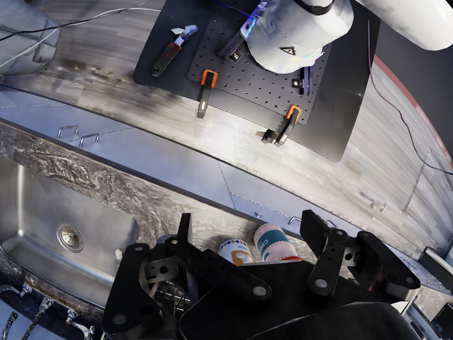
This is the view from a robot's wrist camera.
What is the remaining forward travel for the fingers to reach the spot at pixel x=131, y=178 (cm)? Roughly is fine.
It's 26 cm.
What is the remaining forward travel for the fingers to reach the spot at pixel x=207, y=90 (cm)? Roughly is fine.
It's 31 cm.
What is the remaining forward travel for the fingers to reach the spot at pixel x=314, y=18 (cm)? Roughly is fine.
It's 8 cm.
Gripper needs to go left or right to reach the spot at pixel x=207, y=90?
Should be left.
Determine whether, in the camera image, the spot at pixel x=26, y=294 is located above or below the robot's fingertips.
In the camera image, the spot at pixel x=26, y=294 is below the robot's fingertips.
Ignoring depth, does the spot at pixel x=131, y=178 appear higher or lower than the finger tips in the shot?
The spot at pixel x=131, y=178 is higher in the shot.
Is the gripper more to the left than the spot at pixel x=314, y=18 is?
Yes
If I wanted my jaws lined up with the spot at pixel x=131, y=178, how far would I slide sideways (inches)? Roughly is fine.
That's 7 in to the left.
